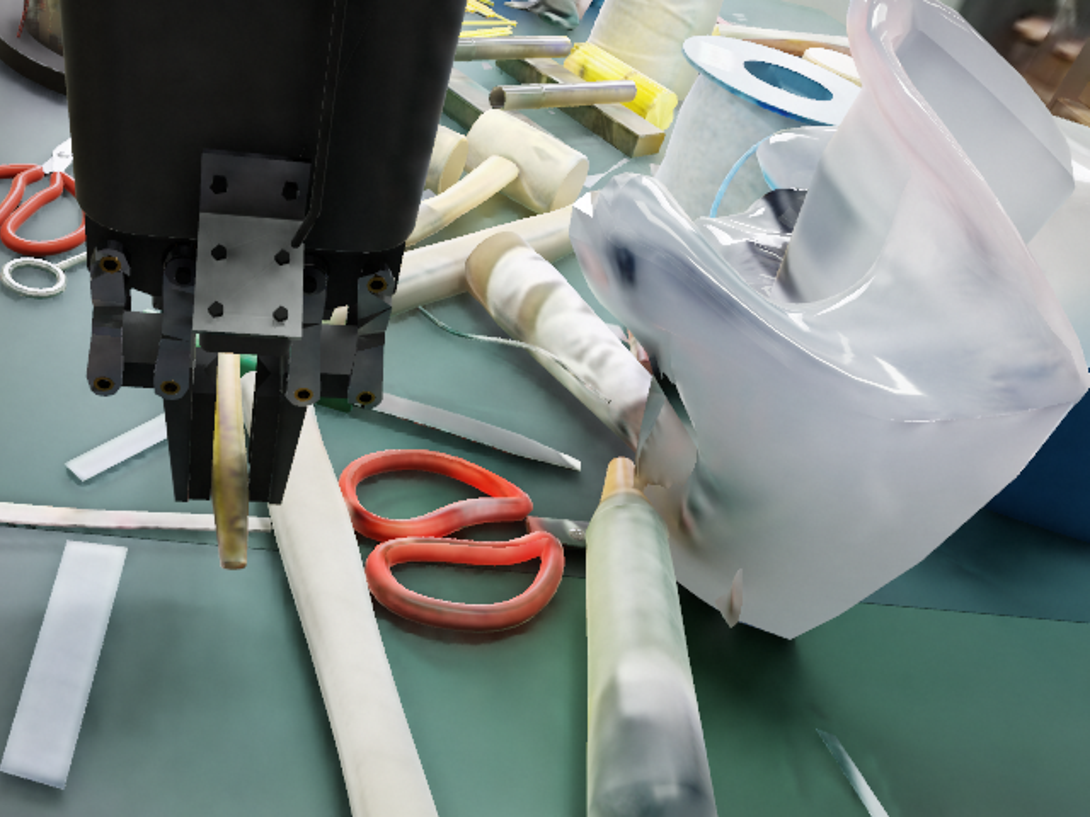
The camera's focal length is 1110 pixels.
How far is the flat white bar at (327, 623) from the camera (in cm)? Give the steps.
Real size: about 2.8 cm
Edge pixels: (303, 631), (372, 611)
Size in pixels = sqrt((372 - 303)^2 + (631 - 611)^2) = 72 px
Depth = focal length * real size / size in pixels = 1110 * 2.8 / 72 = 43.2 cm
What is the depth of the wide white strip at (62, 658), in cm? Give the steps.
Real size: about 2.2 cm
Edge pixels: (34, 651), (95, 668)
Size in pixels = sqrt((95 - 34)^2 + (668 - 651)^2) = 63 px
Depth = focal length * real size / size in pixels = 1110 * 2.2 / 63 = 38.8 cm
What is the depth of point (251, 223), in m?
0.288
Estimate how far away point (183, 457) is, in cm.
37.2
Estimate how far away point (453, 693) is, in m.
0.438
